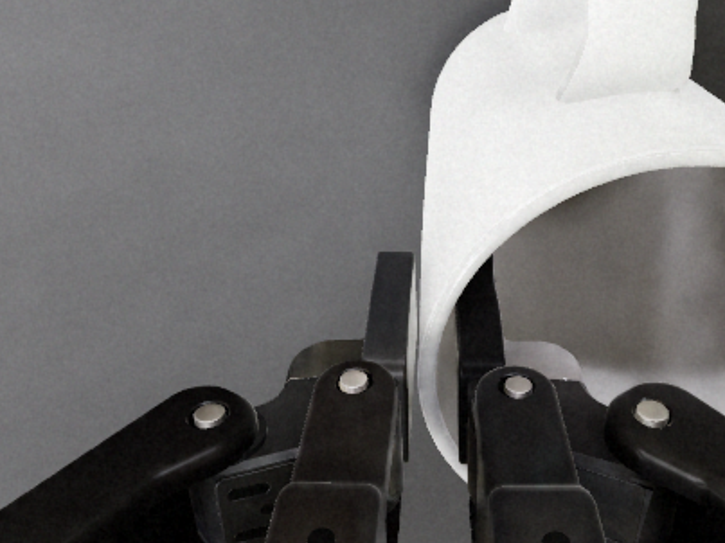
(1) How much more remote from the camera is the spot at (x=617, y=342) than the spot at (x=585, y=453)? Round it. Answer in a sentence.
Solution: The distance from the camera to the spot at (x=617, y=342) exceeds that to the spot at (x=585, y=453) by 9 cm.
(2) How much more remote from the camera is the spot at (x=475, y=168) than the spot at (x=125, y=504)? Round it. Answer in a sentence.
Solution: The distance from the camera to the spot at (x=475, y=168) exceeds that to the spot at (x=125, y=504) by 4 cm.
(3) Estimate, in the real 3D scene, the distance from the spot at (x=108, y=177) to the spot at (x=238, y=164). Round it. Answer in a sentence.
Solution: Measured point to point, the spot at (x=108, y=177) and the spot at (x=238, y=164) are 4 cm apart.
(4) What distance is the spot at (x=238, y=164) from the camera at? Round it. Answer in a sentence.
Solution: Looking through the camera, the spot at (x=238, y=164) is about 25 cm away.
(5) Is the spot at (x=108, y=177) more than 60 cm from where the picture was taken? True or false?
Solution: false
(6) If I drew a straight line from the spot at (x=182, y=162) to the spot at (x=585, y=453), how long would it be? Round it. Answer in a sentence.
Solution: Taking depth into account, the spot at (x=182, y=162) and the spot at (x=585, y=453) are 19 cm apart.
(7) Distance of the spot at (x=475, y=168) relative to the spot at (x=617, y=342)? Round it. Answer in a sentence.
Solution: The direct distance between the spot at (x=617, y=342) and the spot at (x=475, y=168) works out to 8 cm.
(8) From where this photo was taken, how far away is the spot at (x=182, y=162)? Round it. Answer in a sentence.
Solution: The spot at (x=182, y=162) lies at roughly 25 cm from the camera.
